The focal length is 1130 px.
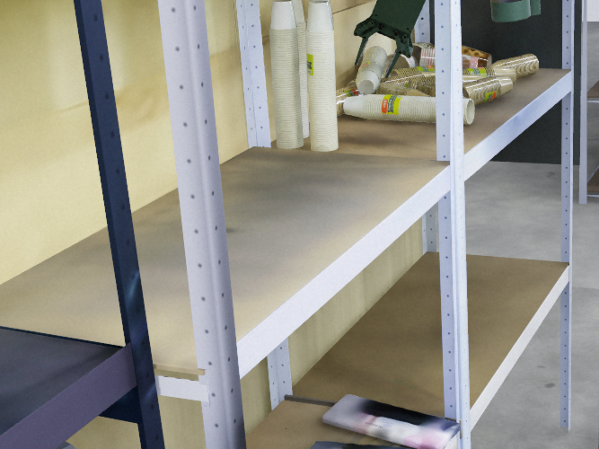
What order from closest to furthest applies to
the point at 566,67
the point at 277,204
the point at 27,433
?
the point at 27,433
the point at 277,204
the point at 566,67

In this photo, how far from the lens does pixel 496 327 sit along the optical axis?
100.74 inches

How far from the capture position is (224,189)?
189.3cm

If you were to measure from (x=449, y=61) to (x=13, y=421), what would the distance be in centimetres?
111.7

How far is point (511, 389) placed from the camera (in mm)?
3311

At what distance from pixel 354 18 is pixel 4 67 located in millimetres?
1179

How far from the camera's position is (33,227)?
158.9cm

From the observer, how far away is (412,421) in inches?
83.80

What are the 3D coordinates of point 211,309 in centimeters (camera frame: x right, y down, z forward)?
(-9.3, 9.0, 120.9)

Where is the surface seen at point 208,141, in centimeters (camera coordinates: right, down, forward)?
(-9.2, -8.5, 116.6)

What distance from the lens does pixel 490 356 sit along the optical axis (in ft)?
7.912

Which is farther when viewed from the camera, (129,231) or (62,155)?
(62,155)

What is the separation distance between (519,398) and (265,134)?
147.2cm

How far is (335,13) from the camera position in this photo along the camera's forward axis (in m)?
2.456

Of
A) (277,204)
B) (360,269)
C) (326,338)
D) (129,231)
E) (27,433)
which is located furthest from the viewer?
(326,338)

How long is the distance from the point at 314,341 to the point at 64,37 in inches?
43.44

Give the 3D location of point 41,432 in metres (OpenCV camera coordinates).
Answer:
(-0.241, 0.195, 1.070)

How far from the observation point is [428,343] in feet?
8.212

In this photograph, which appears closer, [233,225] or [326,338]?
[233,225]

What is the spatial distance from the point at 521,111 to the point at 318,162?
0.559 metres

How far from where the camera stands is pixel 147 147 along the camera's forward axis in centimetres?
183.1

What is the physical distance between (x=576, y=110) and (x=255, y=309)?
164.1 centimetres

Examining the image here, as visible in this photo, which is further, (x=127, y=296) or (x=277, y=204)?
(x=277, y=204)
